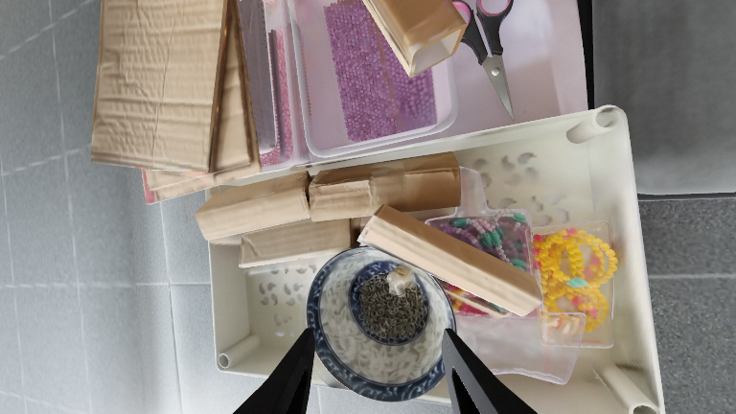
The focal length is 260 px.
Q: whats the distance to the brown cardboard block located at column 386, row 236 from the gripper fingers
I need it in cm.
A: About 6.4 centimetres.
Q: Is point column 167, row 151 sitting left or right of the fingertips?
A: Left, judging by the image.
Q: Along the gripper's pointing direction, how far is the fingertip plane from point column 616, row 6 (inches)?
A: Approximately 7.2 inches.
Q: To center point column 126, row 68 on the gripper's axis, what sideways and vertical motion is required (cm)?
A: The in-plane displacement from the gripper axis to point column 126, row 68 amounts to 18.9 centimetres to the left and 11.8 centimetres up.
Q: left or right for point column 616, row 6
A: Should be right.
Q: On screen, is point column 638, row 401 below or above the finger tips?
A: Point column 638, row 401 appears below the finger tips in the photo.
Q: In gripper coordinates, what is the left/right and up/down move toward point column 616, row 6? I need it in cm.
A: To line the gripper up with point column 616, row 6 in its own frame, it should move 20.3 centimetres to the right and 16.7 centimetres up.
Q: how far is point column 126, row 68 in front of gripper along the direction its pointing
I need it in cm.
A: Around 13.9 centimetres forward.
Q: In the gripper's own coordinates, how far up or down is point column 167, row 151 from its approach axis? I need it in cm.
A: For the arm to point straight at point column 167, row 151, its up/down shift in the gripper's frame is 6.3 centimetres up.
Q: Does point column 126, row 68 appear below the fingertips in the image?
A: No.
